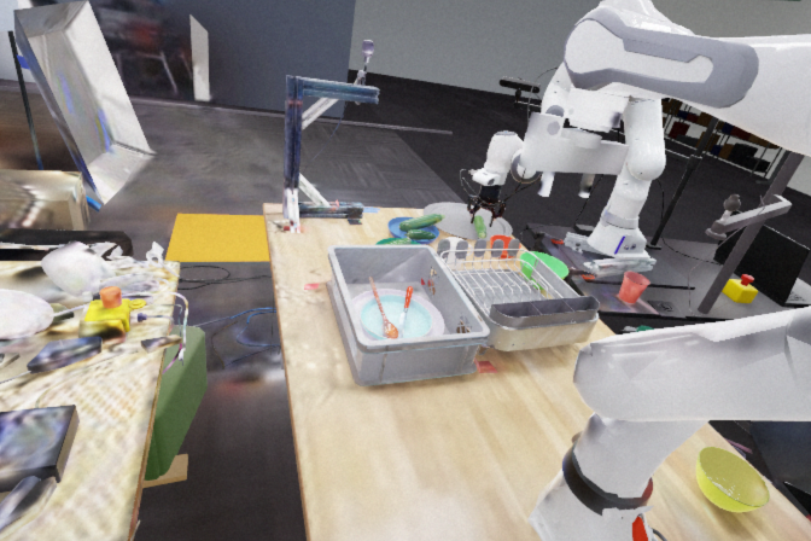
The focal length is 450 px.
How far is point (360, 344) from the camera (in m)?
0.891
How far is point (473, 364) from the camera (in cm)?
104.6
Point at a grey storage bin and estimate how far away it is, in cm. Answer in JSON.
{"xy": [363, 366], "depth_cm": 91.0}
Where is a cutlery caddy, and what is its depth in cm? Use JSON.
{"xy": [535, 312], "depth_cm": 104.3}
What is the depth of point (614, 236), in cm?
156.2
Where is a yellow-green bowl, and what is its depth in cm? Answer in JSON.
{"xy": [735, 487], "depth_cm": 87.9}
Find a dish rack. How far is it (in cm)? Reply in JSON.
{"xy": [486, 279], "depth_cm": 137.0}
